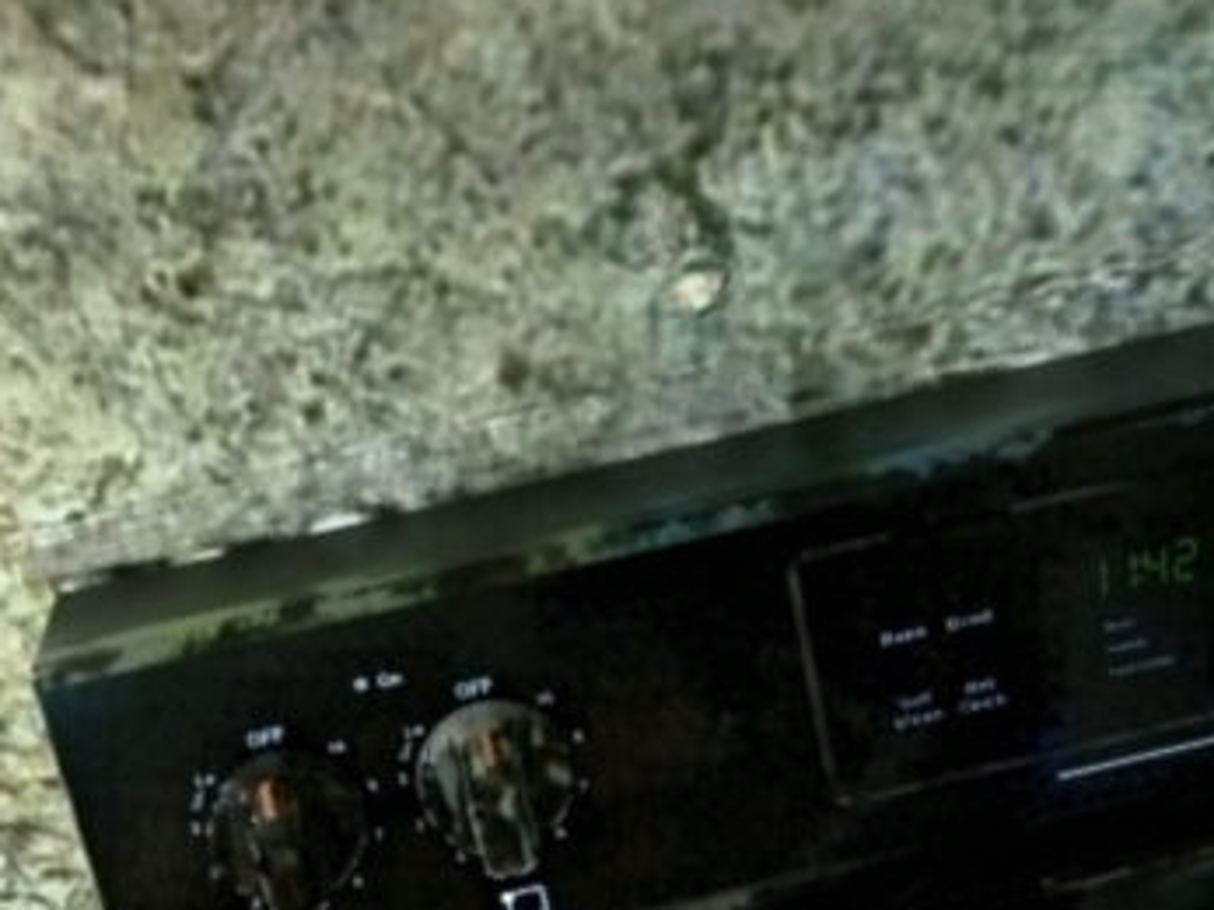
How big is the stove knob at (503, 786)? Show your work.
Actual size ≈ 5.4 cm
Edge pixels: (426, 742), (560, 818)
Apparent size = sqrt((560 - 426)^2 + (818 - 742)^2) = 154 px
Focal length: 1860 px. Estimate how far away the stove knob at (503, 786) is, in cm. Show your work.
Depth = focal length * actual size / apparent size = 1860 * 5.4 / 154 = 65.2 cm
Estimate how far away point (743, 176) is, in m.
0.643
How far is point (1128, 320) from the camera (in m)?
0.694
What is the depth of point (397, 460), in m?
0.676
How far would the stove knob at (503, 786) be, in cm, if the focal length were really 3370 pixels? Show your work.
Depth = focal length * actual size / apparent size = 3370 * 5.4 / 154 = 118.2 cm
